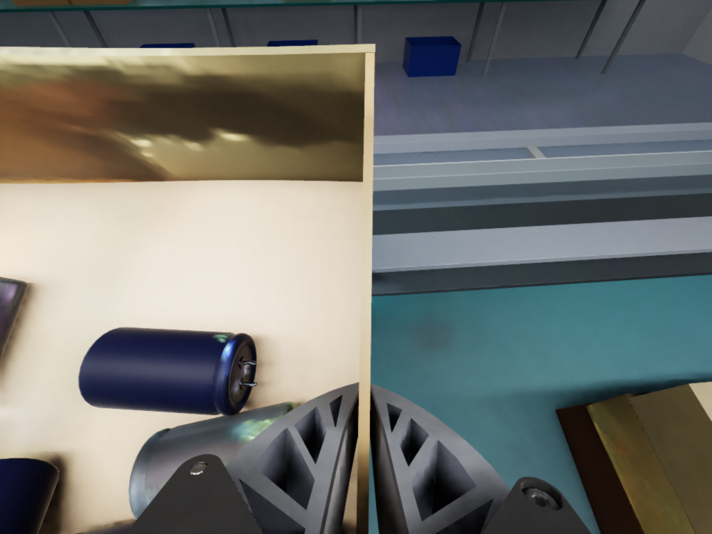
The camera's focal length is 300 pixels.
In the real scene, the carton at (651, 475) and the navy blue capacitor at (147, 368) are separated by 52 cm, point to point.
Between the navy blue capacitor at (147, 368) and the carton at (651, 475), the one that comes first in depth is the navy blue capacitor.
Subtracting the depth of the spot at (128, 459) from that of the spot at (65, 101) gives -3 cm.
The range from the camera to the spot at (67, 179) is 18 cm.
